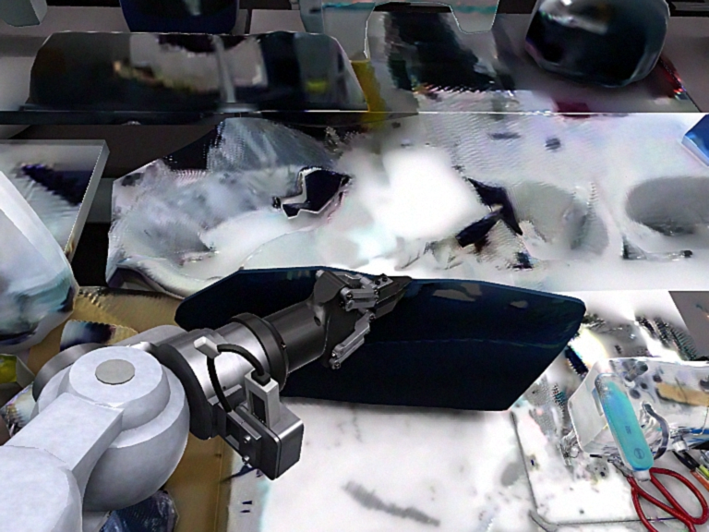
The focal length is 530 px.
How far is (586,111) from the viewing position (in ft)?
4.296

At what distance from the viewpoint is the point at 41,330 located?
0.828 metres

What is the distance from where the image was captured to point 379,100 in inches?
51.11

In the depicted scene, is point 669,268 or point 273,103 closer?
point 669,268

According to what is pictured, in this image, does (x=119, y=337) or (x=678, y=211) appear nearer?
(x=119, y=337)

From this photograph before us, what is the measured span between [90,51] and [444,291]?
1.042 m

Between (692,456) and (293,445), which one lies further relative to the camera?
(692,456)

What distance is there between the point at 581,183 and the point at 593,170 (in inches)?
2.41

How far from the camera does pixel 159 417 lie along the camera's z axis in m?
0.321

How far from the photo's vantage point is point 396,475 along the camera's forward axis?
2.434 ft

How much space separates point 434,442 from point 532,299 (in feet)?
1.036

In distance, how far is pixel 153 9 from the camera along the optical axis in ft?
4.167

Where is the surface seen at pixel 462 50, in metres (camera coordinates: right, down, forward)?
(0.298, -0.598, 1.462)

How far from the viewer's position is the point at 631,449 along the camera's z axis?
21.45 inches

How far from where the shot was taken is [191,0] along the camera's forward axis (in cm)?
126.2

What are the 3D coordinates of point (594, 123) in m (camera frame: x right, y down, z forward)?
(0.589, -0.349, 1.290)

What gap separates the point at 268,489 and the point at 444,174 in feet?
2.395
